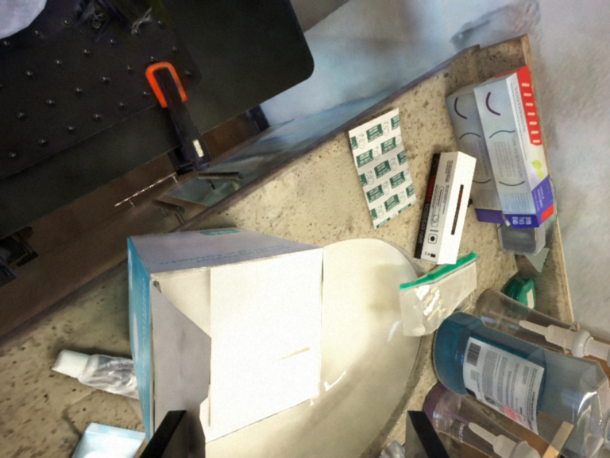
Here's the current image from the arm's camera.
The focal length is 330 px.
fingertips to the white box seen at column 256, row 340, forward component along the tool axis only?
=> 0.050 m.
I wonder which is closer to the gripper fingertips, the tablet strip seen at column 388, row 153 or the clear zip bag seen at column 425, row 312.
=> The tablet strip.
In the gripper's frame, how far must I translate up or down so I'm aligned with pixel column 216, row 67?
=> Up 0.233 m.
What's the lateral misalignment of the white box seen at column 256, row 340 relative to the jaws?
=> Left 0.025 m.
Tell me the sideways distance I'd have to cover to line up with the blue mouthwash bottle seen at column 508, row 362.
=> Right 0.279 m.
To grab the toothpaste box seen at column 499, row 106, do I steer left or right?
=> Right.
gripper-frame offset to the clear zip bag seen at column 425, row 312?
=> Right 0.193 m, then down 0.096 m, then forward 0.371 m.
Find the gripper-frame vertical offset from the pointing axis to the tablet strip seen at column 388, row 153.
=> Up 0.142 m.
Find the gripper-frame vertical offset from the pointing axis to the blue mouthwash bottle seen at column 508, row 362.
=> Down 0.137 m.
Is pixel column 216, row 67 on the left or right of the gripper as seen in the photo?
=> Left.
